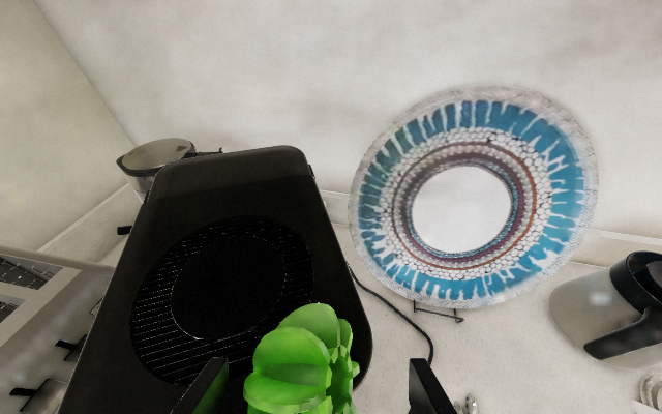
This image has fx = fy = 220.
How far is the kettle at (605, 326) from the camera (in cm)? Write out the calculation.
Physical span ≈ 16.9 cm
Opposite edges: (605, 268), (605, 363)
Span in pixels = 363 − 268 = 95 px
Depth = focal length × physical span ÷ span in pixels = 220 × 16.9 ÷ 95 = 39.1 cm
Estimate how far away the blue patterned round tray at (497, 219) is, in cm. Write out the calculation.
Physical span ≈ 42.1 cm
Opposite edges: (396, 118), (552, 275)
Span in pixels = √((552 − 396)² + (275 − 118)²) = 221 px
Depth = focal length × physical span ÷ span in pixels = 220 × 42.1 ÷ 221 = 41.9 cm
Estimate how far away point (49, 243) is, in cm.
46.4
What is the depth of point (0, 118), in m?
0.387
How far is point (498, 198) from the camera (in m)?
0.409
